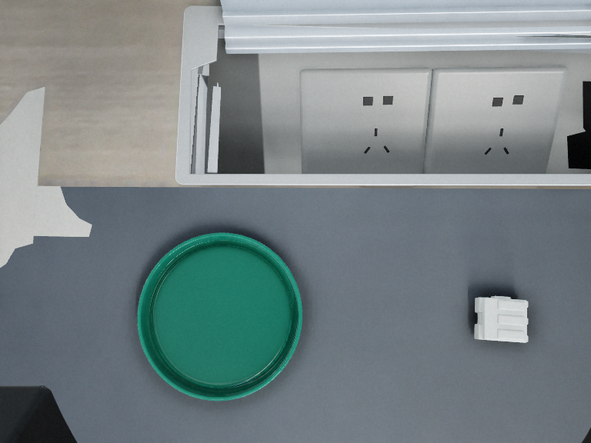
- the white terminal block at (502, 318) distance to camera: 31 centimeters.
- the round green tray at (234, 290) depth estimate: 32 centimeters.
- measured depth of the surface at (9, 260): 34 centimeters.
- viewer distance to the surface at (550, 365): 31 centimeters.
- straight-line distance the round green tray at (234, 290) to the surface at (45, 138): 15 centimeters.
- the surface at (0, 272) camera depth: 33 centimeters.
